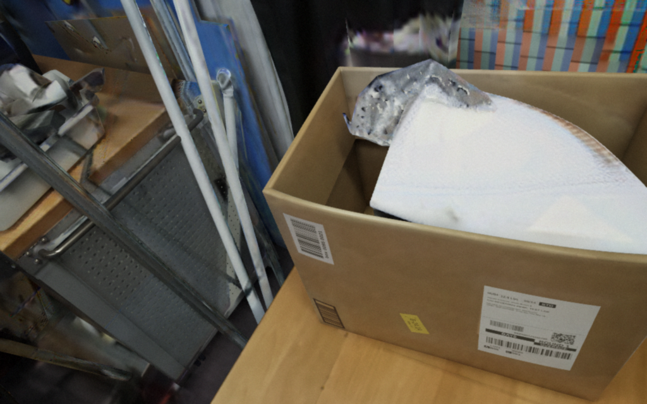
**Question:** What is the depth value of the spot at (175, 189)?
[1] 294 mm [2] 2467 mm [3] 597 mm [4] 1214 mm
**Answer:** 4

**Question:** Is the spot at (114, 105) out past 3000 mm from the camera?
[1] No [2] Yes
**Answer:** 1

**Question:** In this picture, how far from the camera is the spot at (224, 368)?
[1] 2824 mm [2] 939 mm [3] 1628 mm
**Answer:** 3

